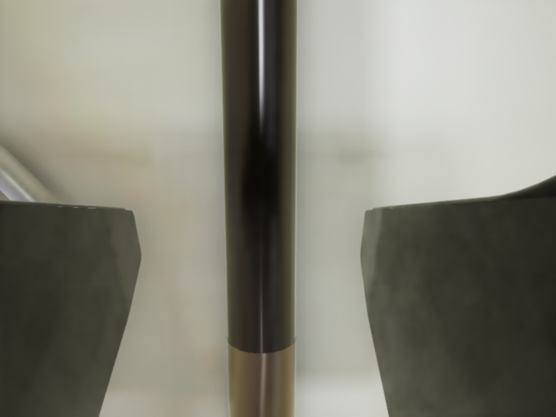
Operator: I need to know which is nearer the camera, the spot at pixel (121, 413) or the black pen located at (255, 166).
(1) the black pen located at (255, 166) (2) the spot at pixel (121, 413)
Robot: 1
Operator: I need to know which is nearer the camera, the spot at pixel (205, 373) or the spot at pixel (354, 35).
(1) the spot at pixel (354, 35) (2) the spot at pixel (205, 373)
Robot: 1
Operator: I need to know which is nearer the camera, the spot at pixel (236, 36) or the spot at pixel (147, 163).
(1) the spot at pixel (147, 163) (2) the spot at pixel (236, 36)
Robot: 2
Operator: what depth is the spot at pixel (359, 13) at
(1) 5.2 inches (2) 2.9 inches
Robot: 1
